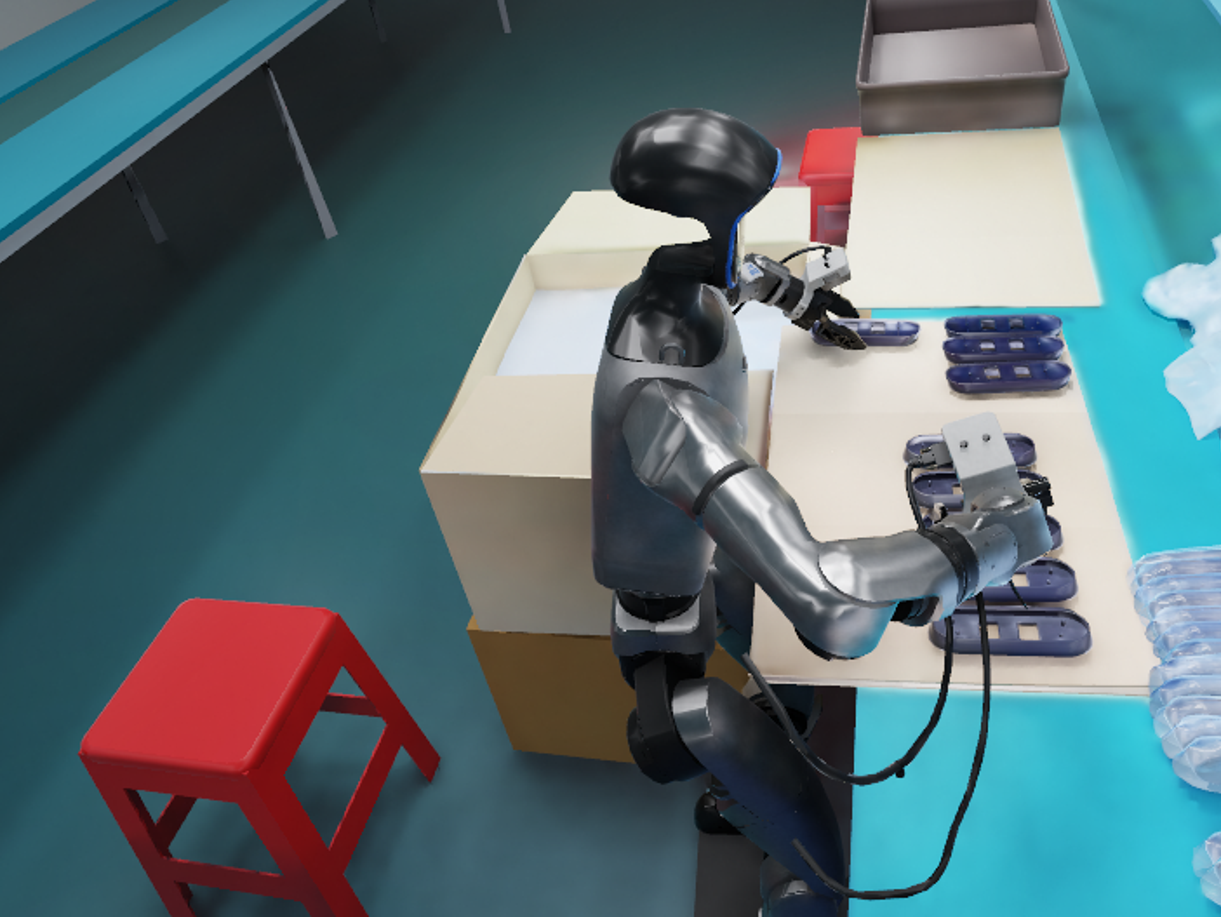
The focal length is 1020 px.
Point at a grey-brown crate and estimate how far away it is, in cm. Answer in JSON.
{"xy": [971, 70], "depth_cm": 218.2}
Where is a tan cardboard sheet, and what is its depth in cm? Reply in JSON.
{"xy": [933, 225], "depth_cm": 168.8}
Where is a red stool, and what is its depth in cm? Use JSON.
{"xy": [242, 731], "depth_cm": 141.9}
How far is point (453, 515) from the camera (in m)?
1.490
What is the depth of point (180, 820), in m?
1.674
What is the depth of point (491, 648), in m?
1.677
